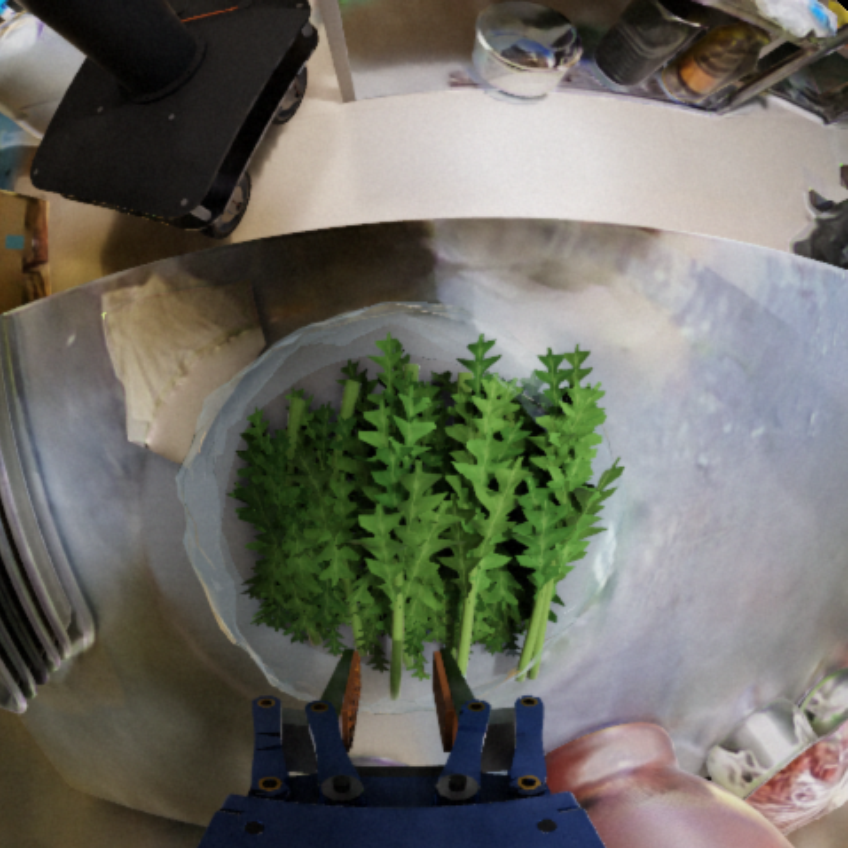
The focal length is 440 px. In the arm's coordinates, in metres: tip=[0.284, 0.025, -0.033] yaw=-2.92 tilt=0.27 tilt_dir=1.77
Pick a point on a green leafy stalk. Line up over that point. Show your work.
Green leafy stalk: at (394, 455)
Going straight down, the gripper lands at: (397, 604)
Gap right in the picture ≈ -0.001 m
Gap up in the picture ≈ 0.090 m
Picture right, in the arm's axes = (cos(yaw), sin(yaw)) = (cos(-2.92), sin(-2.92)) = (-0.976, -0.220)
Picture up, in the arm's axes = (-sin(yaw), cos(yaw)) = (0.220, -0.976)
Move = gap right × picture right + gap up × picture up = -0.001 × (-0.976, -0.220) + 0.090 × (0.220, -0.976) = (0.021, -0.088) m
New position = tip + move = (0.284, 0.025) + (0.021, -0.088) = (0.305, -0.063) m
Distance to move = √(0.021² + (-0.088)²) = 0.090 m
Lined up to begin with (within 0.02 m)? 0.090 ≥ 0.02, so no
